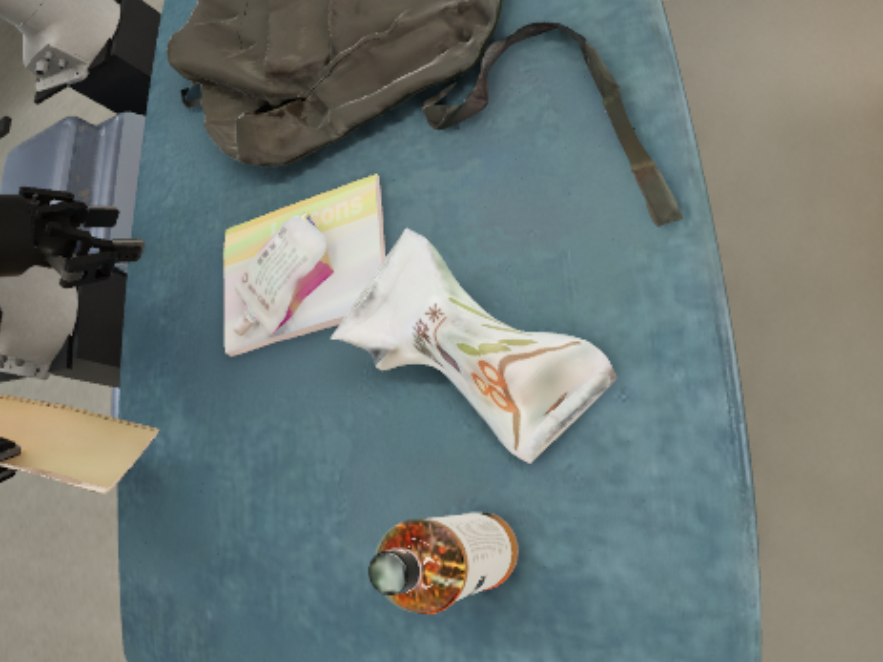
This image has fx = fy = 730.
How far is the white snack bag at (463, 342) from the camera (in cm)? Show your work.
Real span ~ 21.4 cm
Endpoints: (369, 282), (577, 415)
Apparent span = sqrt((577 - 369)**2 + (415 - 282)**2) = 247 px
Depth = focal length * real span / apparent span = 730 * 21.4 / 247 = 63.2 cm
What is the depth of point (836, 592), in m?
1.07
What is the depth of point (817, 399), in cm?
117.4
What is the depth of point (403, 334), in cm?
62.4
